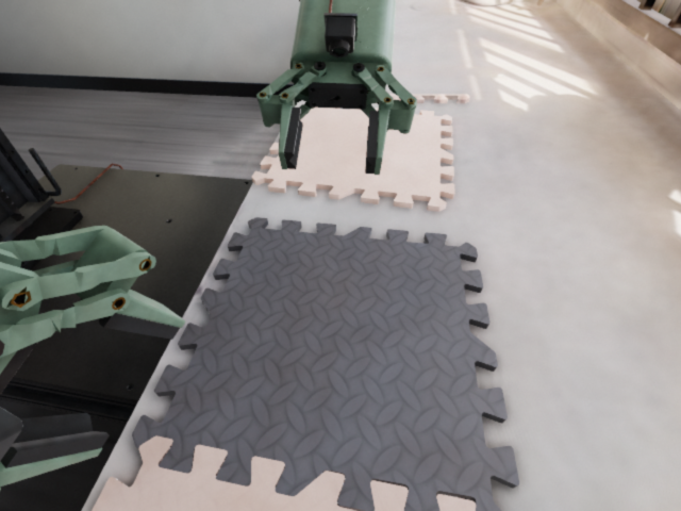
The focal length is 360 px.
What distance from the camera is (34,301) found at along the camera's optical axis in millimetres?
120

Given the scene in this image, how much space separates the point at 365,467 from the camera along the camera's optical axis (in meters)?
0.272

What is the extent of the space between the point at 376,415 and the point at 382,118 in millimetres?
247

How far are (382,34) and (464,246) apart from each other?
247 millimetres

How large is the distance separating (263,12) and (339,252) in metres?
1.864

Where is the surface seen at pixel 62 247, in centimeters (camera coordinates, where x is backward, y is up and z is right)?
(-14.7, 0.4, -11.9)

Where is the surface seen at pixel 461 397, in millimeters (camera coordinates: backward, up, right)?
(-311, -121, 103)

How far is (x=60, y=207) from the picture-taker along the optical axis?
766 millimetres

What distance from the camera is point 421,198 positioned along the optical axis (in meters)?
0.514

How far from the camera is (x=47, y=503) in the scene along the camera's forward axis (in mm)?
694

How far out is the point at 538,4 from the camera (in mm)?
1298

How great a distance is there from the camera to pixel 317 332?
353mm

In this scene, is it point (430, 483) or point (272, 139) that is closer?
point (430, 483)

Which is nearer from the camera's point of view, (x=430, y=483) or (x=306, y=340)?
(x=430, y=483)

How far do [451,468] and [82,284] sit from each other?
10.78 inches

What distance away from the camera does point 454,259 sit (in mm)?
425

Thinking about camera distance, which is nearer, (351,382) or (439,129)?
(351,382)
